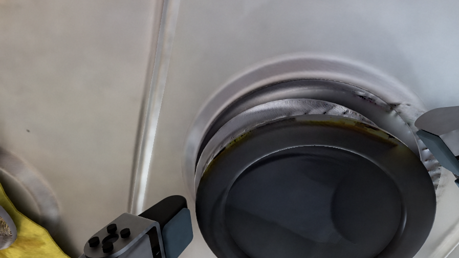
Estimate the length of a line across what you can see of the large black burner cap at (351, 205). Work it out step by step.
Real size: about 12.7 cm
Endpoints: (195, 205), (436, 205)
Size in pixels = 436 - 195 = 241 px
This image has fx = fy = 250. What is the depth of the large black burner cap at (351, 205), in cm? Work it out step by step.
Distance = focal length * real size / size in pixels = 250 * 12.7 / 241 = 13.2 cm
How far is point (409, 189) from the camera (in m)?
0.124
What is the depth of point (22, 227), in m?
0.192
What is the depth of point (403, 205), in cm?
13.0
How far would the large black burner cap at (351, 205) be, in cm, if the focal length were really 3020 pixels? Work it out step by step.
Distance = focal length * real size / size in pixels = 3020 * 12.7 / 241 = 159.1 cm
